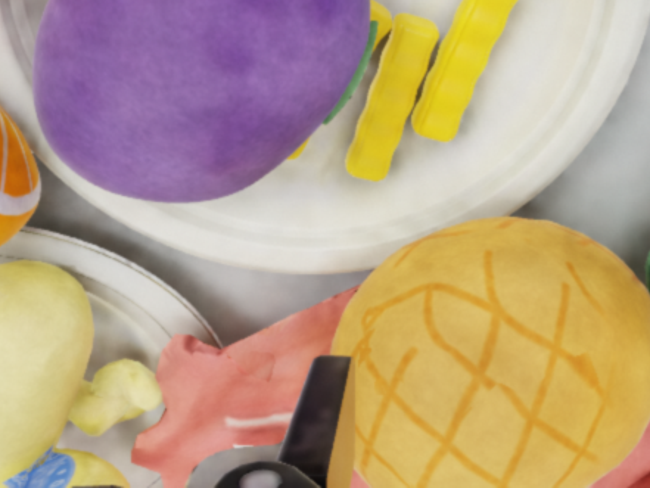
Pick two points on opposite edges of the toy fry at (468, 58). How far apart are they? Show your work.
True size ~ 1.4 cm
Edges: (440, 45), (484, 66)
Size in pixels = sqrt((484 - 440)**2 + (66 - 45)**2) = 49 px
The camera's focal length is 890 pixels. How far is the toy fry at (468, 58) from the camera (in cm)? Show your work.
Depth = focal length * true size / size in pixels = 890 * 1.4 / 49 = 25.4 cm
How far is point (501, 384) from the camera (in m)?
0.226
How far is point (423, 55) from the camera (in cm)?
25.0
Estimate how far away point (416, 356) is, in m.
0.228
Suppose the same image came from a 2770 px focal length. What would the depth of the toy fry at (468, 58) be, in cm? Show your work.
Depth = focal length * true size / size in pixels = 2770 * 1.4 / 49 = 79.1 cm
